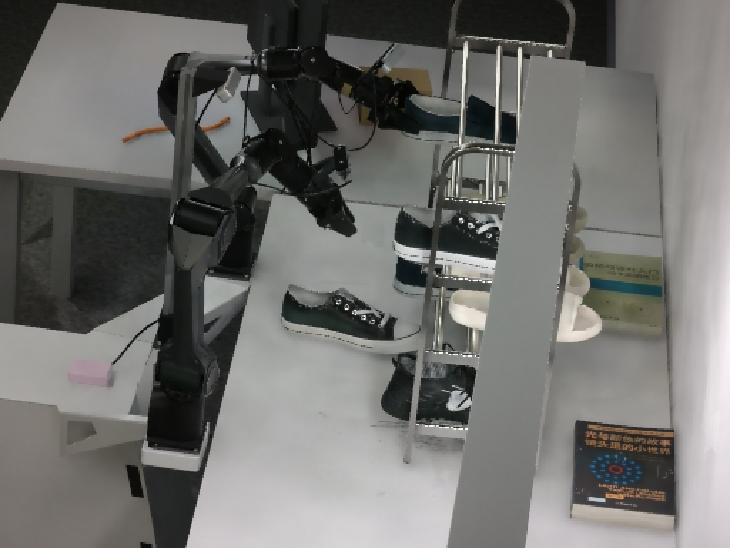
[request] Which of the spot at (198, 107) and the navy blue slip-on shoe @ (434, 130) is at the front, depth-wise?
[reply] navy blue slip-on shoe @ (434, 130)
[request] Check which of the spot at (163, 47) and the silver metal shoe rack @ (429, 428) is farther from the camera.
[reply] spot at (163, 47)
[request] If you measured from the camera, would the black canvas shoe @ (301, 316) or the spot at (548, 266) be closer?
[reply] spot at (548, 266)
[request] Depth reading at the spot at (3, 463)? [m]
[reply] 4.52
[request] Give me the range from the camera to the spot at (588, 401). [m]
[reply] 4.47
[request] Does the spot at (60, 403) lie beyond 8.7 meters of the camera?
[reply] no
